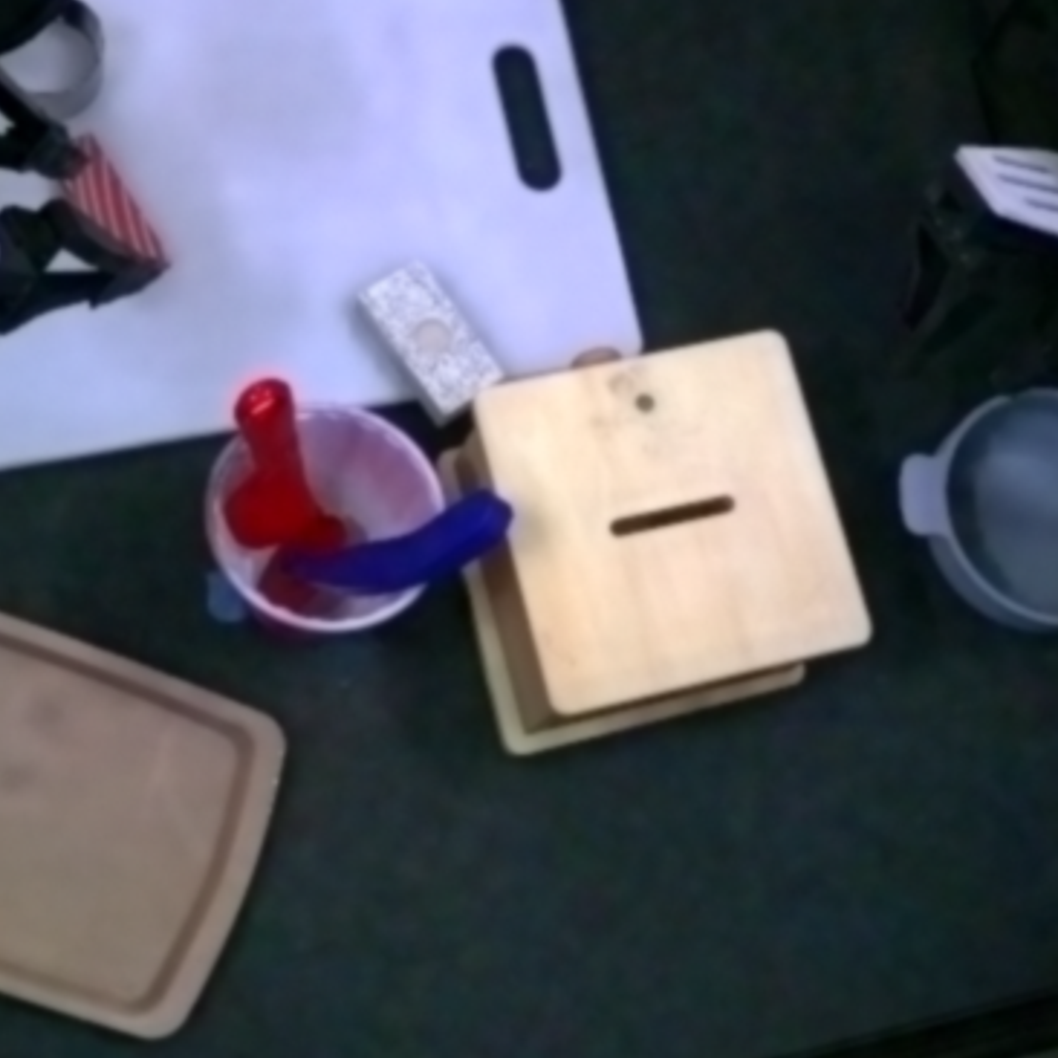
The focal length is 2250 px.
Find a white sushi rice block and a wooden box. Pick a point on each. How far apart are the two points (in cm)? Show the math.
White sushi rice block: pixel (437, 359), depth ≈ 107.4 cm
Wooden box: pixel (643, 492), depth ≈ 98.6 cm
Difference across the image ≈ 11.1 cm
Depth difference = 107.4 - 98.6 = 8.8 cm
Distance = sqrt(difference across the image^2 + depth difference^2) = sqrt(11.1^2 + 8.8^2) = 14.2 cm
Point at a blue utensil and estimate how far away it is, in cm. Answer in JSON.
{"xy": [411, 559], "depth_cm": 94.7}
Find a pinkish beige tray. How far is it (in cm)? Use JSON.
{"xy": [70, 796], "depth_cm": 100.8}
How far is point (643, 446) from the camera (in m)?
0.993
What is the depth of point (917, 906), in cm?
106.6
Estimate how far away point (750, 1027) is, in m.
1.035
